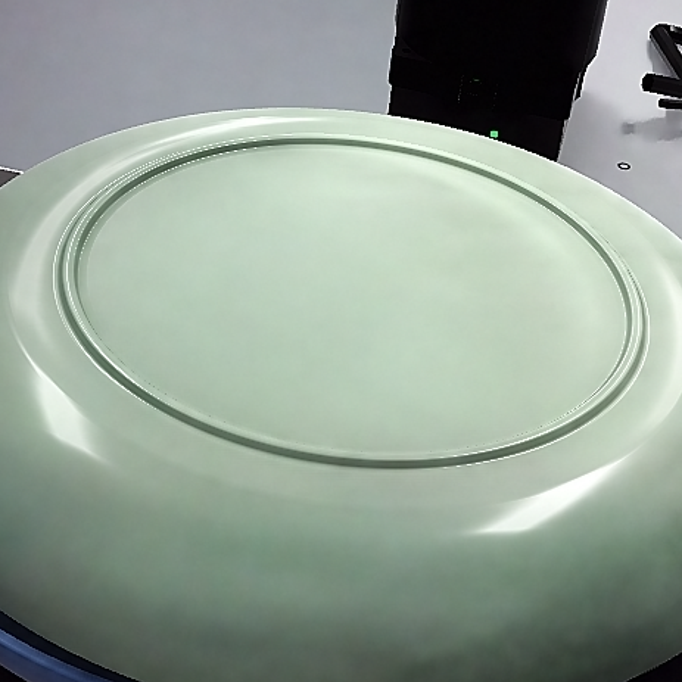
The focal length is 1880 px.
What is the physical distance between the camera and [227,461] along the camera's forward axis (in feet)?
1.11

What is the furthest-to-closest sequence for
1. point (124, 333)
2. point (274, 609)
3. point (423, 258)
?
1. point (423, 258)
2. point (124, 333)
3. point (274, 609)

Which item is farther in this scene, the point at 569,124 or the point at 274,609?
the point at 569,124

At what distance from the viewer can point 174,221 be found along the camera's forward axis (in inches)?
15.85

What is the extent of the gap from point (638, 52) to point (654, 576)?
31.0 cm

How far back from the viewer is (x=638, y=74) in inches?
23.79

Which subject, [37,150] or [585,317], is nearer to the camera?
[585,317]

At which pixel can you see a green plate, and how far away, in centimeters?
(343,321), 37.9 centimeters

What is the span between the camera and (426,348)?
37.4cm

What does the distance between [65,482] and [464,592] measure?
7.4 cm

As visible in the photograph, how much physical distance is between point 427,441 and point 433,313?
0.04 metres

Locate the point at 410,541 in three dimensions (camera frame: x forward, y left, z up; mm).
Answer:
(329, -12, -35)

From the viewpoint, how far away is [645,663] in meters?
0.34

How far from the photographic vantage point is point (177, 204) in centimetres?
40.9

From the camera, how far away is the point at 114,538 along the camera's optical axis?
0.33m

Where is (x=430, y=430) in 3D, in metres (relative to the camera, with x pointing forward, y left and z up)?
(0.352, -0.017, -0.017)

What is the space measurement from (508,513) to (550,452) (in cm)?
1.9

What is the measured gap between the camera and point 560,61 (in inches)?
21.06
